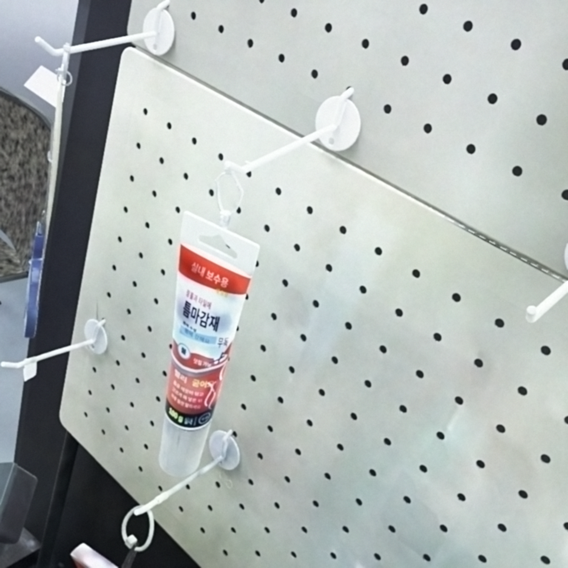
Question: what's the gap in depth from point column 220, row 290 to the blue handled scissors near column 33, row 272
A: 4.6 centimeters
B: 12.3 centimeters
C: 7.6 centimeters
Answer: B

Question: Which is nearer to us in this shot, point column 552, row 195 or point column 14, row 115?
A: point column 552, row 195
B: point column 14, row 115
Answer: A

Question: Does point column 456, row 115 or point column 78, row 288 sit farther from the camera?
A: point column 78, row 288
B: point column 456, row 115
Answer: A

Question: Tell me how far into the scene point column 30, row 173 sits, measured from the camera.
A: 108.8 centimeters
B: 30.5 centimeters
C: 205.4 centimeters
D: 57.6 centimeters
Answer: C

Question: Report the depth value at point column 399, row 176.
A: 41.1 centimeters
B: 18.8 centimeters
Answer: A

Question: How far are point column 14, row 115 and the blue handled scissors near column 33, row 272 from each other?
A: 174.8 centimeters
B: 32.1 centimeters
C: 99.3 centimeters
D: 56.4 centimeters
Answer: A

